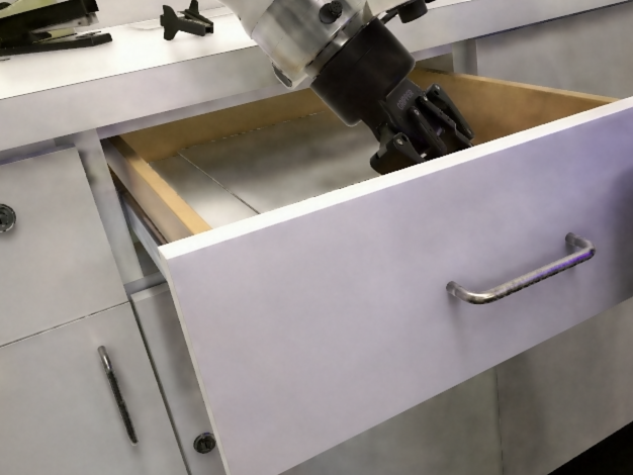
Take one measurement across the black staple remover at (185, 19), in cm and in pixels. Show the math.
Actual span ≈ 4.8 cm
Opposite edges: (159, 22), (204, 17)
Apparent span = √((204 - 159)² + (22 - 17)²) = 45 px
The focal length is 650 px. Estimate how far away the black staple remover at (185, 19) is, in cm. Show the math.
Depth = focal length · actual span / apparent span = 650 · 4.8 / 45 = 69.3 cm
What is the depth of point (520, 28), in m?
0.749
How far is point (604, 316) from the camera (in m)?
1.002
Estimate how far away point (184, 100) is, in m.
0.559
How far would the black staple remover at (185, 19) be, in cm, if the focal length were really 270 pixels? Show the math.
Depth = focal length · actual span / apparent span = 270 · 4.8 / 45 = 28.8 cm
